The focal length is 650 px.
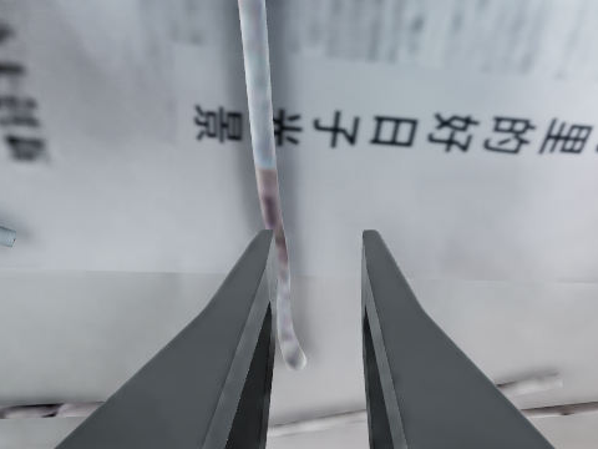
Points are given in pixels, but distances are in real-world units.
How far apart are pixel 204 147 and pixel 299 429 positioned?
0.419 ft

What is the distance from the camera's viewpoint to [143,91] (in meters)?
0.144

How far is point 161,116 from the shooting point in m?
0.148

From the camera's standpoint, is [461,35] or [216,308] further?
[461,35]

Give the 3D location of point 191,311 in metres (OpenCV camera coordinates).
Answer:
(-0.033, 0.026, 0.199)

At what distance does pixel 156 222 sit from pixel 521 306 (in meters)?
0.110

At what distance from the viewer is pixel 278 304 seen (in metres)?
0.186

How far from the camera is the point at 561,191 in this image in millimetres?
160

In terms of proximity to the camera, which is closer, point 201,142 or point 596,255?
point 201,142

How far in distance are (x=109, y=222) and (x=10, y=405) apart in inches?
4.28

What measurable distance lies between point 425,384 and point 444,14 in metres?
0.078

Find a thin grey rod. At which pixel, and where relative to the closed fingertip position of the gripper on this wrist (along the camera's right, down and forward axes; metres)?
[262, 142], offset (-0.012, -0.023, 0.007)

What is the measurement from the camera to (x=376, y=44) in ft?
0.437

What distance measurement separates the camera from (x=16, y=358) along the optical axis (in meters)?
0.220

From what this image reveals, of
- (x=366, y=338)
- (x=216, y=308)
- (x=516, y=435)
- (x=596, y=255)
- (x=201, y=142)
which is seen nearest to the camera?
(x=516, y=435)

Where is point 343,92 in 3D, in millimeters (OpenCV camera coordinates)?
(10, -29, 142)

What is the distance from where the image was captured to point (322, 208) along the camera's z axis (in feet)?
0.546

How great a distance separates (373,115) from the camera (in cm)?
14.6
